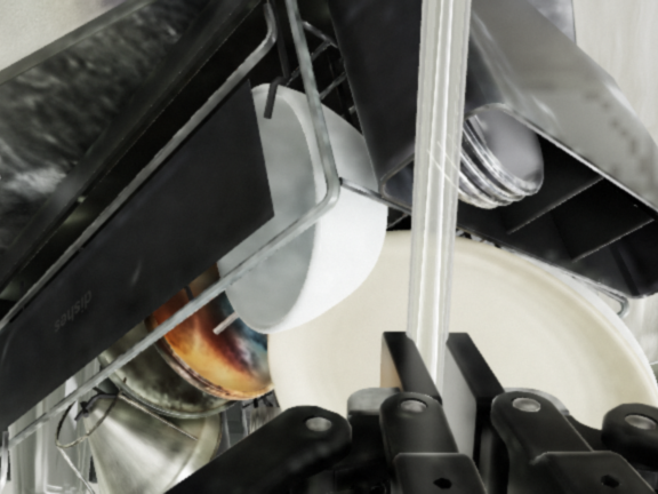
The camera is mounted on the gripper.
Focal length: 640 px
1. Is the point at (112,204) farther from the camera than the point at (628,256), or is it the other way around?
The point at (628,256).
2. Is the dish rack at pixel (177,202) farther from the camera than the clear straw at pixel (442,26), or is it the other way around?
The dish rack.
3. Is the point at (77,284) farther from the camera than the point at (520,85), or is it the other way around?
The point at (77,284).
